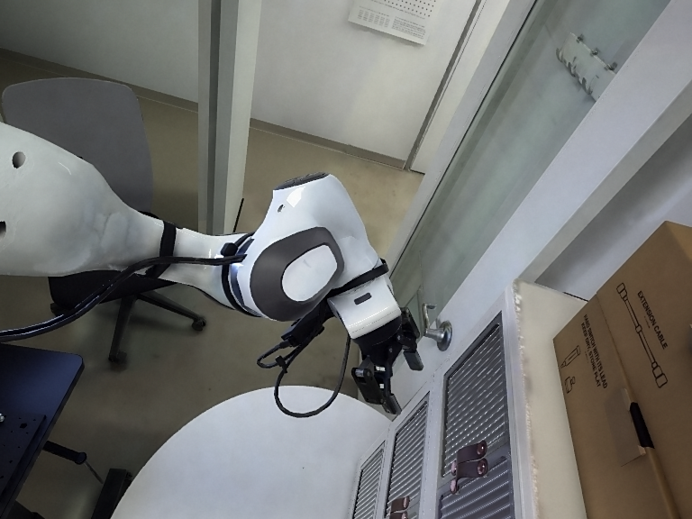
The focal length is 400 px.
Is the spot at (291, 437) nearer to the camera than the brown cardboard box at (598, 426), or the other way round?
Answer: brown cardboard box at (598, 426)
Please tell me whether the spot at (228, 370) or the spot at (180, 516) is farther from the camera.
Answer: spot at (228, 370)
What's the distance from my viewpoint to the spot at (97, 132)? (Unit: centimeters) Roughly is fine.
Answer: 161
